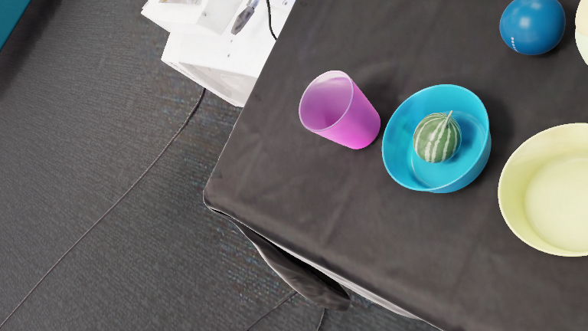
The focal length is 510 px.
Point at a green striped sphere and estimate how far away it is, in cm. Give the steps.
Pixel: (444, 137)
Edges: (429, 114), (444, 161)
Size in the image = sqrt((444 - 429)^2 + (161 - 114)^2) = 49 px
True size: about 5.2 cm
Depth = focal length * true size / size in the image = 510 * 5.2 / 49 = 54.1 cm
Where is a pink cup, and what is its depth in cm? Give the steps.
Pixel: (335, 103)
Edges: (309, 84), (369, 143)
Size in the image = sqrt((369 - 309)^2 + (143 - 84)^2) = 84 px
True size: about 10.3 cm
Depth = focal length * true size / size in the image = 510 * 10.3 / 84 = 62.5 cm
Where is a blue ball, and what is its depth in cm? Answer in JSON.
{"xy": [524, 23], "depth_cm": 49.6}
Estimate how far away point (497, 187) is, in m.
0.52
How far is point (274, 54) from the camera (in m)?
0.82
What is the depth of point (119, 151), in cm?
217.8
